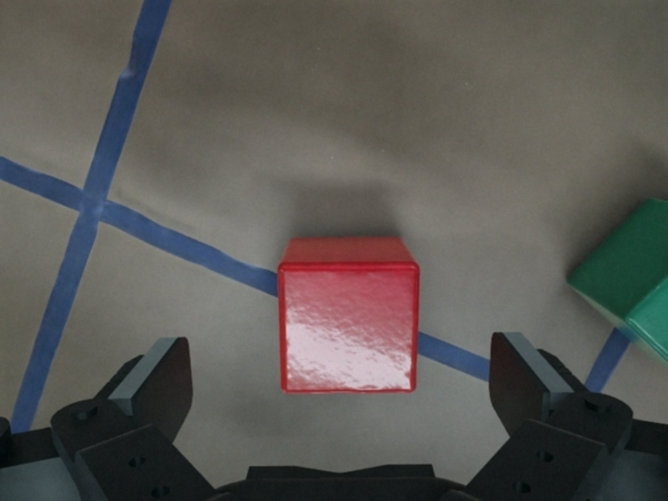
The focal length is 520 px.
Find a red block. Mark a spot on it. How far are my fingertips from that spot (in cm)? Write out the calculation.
Where the fingertips would meet: at (339, 357), depth ≈ 15.4 cm
Red block: at (323, 303), depth ≈ 18.0 cm
Forward = object depth − fingertip depth = 18.0 − 15.4 = 2.6 cm
Right of the fingertips ≈ -0.5 cm
Down from the fingertips ≈ -1.3 cm
Distance = √(forward² + right² + down²) = √(2.6² + (-0.5)² + (-1.3)²) = 2.9 cm
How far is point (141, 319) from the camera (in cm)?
23.4
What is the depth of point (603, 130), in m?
0.216
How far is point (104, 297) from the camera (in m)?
0.232
